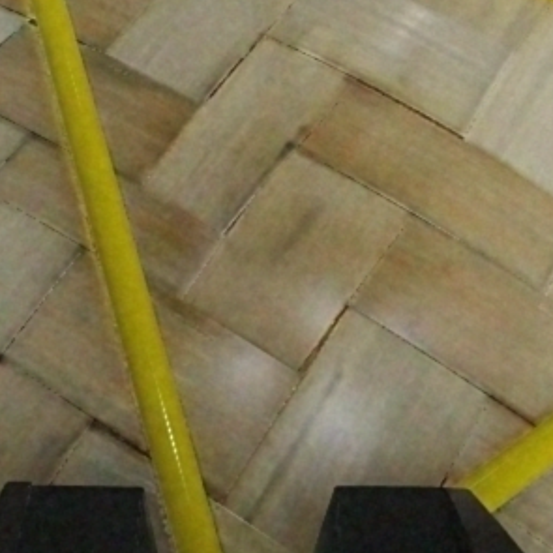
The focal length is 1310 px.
How far would I have to move to get from point (469, 280) to point (349, 315) in a straight line in centimetres? Reply in plain English.
The segment joining point (469, 280) and point (349, 315) has a length of 1.4 cm.

Work out how far point (29, 160) is from the camera's viewpoint. Report lengths in centimetres. Reply in plain English.
The estimated depth of point (29, 160) from the camera is 14.9 cm.

Say the depth of point (192, 122). Report lengths in centimetres. Reply in plain English.
The z-distance from the camera to point (192, 122) is 15.1 cm.

From the camera, how far is point (272, 357) in centimetres? Reply in plain English.
The image puts point (272, 357) at a depth of 13.7 cm.

Say the depth of point (349, 315). Report lengths in centimetres. Reply in plain English.
By my estimate, point (349, 315) is 14.0 cm from the camera.

Find the distance between point (501, 315) and the camera. Report lengths in centimetres. Reply in plain English.
Seen from the camera, point (501, 315) lies at a depth of 14.2 cm.

Estimate how far from the lens point (272, 141) is. Report lengths in centimetres. Reply in plain English.
The depth of point (272, 141) is 15.0 cm.

need distance point (272, 141) to point (192, 122)
Report lengths in centimetres. Reply in plain English.
The direct distance between point (272, 141) and point (192, 122) works out to 1.0 cm.

